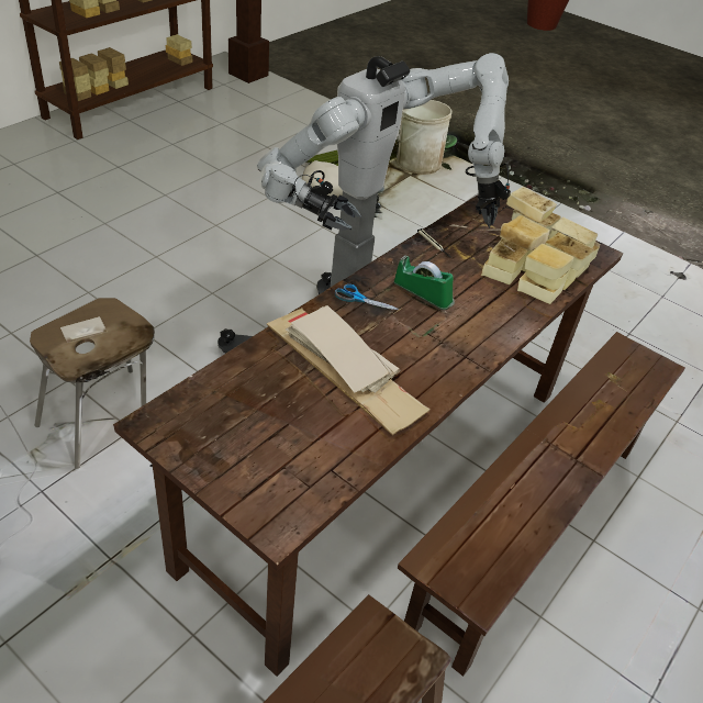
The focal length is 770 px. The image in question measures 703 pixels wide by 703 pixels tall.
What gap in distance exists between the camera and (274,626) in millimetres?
2161

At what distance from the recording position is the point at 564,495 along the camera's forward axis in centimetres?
238.0

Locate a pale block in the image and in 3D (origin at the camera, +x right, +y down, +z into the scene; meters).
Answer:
(577,233), at (0.776, -0.406, 2.651)

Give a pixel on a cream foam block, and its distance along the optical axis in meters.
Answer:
(517, 258), 2.592 meters

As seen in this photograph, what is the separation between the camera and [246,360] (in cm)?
225.1

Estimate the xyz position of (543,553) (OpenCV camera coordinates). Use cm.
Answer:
(55.2, 58.1, 222.0)

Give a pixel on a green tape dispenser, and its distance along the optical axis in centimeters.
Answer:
(430, 288), 249.5 centimeters

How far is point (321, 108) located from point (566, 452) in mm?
1358

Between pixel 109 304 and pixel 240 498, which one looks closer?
pixel 240 498

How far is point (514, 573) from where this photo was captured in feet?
7.090

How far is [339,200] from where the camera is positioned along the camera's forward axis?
2.395 meters

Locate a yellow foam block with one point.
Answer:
(528, 230)

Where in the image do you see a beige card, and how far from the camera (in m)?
[321, 330], 2.290 m

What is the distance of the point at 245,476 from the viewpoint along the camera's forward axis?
1.946 meters

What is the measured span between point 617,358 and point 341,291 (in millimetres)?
1112

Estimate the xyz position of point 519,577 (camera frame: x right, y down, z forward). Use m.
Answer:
(0.468, 0.631, 2.154)

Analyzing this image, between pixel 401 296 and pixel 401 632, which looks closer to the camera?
pixel 401 632

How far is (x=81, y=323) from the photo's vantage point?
2.790m

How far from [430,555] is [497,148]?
4.228 ft

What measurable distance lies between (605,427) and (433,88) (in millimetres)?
1307

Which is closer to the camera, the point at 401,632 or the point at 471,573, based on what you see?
the point at 401,632

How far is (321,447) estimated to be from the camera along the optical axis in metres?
2.037
